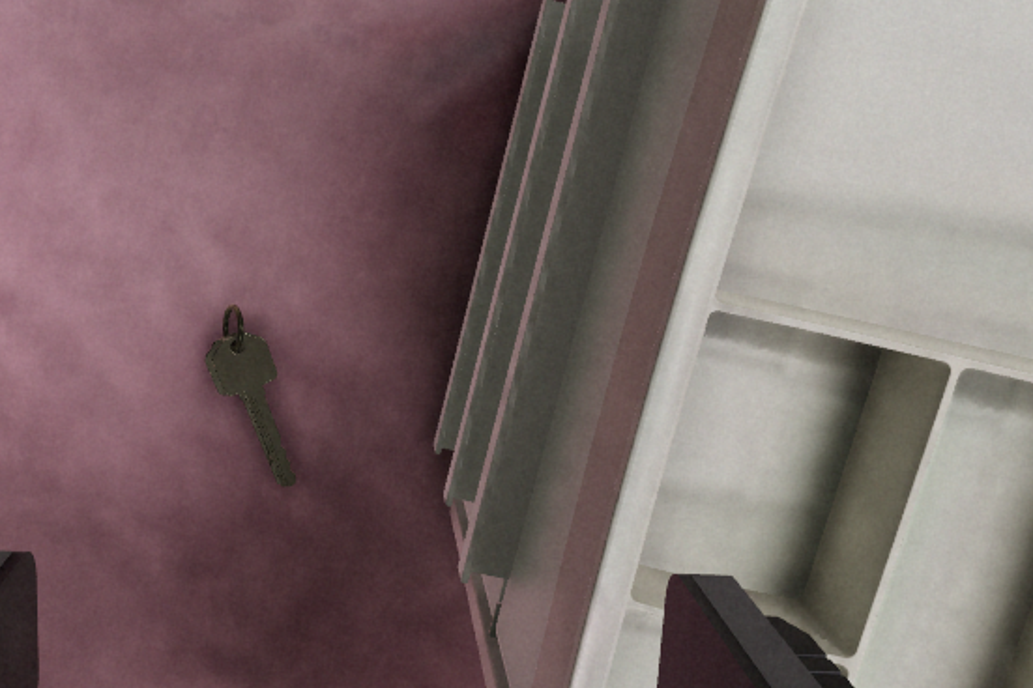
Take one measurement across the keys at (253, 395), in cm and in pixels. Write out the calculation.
Actual size ≈ 6.4 cm
Endpoints: (222, 322), (292, 484)
Size in pixels = sqrt((292 - 222)^2 + (484 - 322)^2) = 176 px
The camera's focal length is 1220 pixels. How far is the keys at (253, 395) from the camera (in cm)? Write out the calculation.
Depth = focal length * actual size / size in pixels = 1220 * 6.4 / 176 = 44.4 cm
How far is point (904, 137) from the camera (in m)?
0.218
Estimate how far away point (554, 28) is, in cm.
40.9
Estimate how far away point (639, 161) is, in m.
0.283
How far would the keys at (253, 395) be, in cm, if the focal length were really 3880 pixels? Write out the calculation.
Depth = focal length * actual size / size in pixels = 3880 * 6.4 / 176 = 141.1 cm
